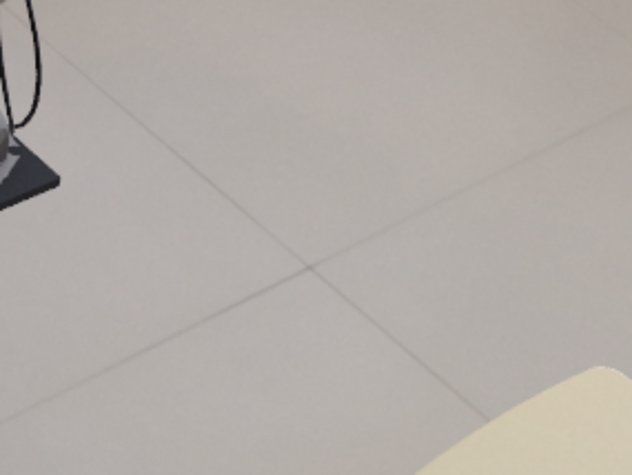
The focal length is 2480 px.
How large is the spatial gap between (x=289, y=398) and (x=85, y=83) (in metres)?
0.610

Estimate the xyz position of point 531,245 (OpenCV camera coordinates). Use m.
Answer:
(0.286, 0.010, 3.308)

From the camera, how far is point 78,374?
2.920 metres

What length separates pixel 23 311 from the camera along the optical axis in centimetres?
297.6

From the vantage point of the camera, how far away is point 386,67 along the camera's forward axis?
3533 millimetres

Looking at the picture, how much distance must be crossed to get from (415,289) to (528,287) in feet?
0.526

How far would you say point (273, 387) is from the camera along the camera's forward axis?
298.3cm

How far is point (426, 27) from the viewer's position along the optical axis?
3632 millimetres

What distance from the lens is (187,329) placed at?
9.917ft

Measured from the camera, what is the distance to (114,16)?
3469mm

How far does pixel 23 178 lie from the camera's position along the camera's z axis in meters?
2.544

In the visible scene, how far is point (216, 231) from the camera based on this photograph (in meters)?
3.174

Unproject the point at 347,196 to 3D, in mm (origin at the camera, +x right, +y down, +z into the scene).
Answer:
(41, -54, 3292)

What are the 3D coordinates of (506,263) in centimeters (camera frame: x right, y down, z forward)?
(25.0, 3.4, 326.8)
